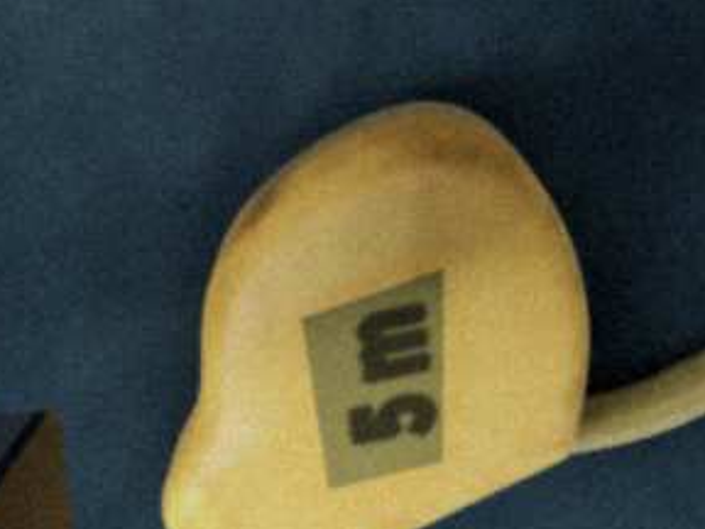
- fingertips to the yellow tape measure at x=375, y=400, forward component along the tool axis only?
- 5.0 centimetres
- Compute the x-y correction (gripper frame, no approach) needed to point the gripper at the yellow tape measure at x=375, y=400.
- Left 0.4 centimetres; down 1.4 centimetres
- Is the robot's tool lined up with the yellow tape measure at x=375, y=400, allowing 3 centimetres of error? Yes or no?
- Yes
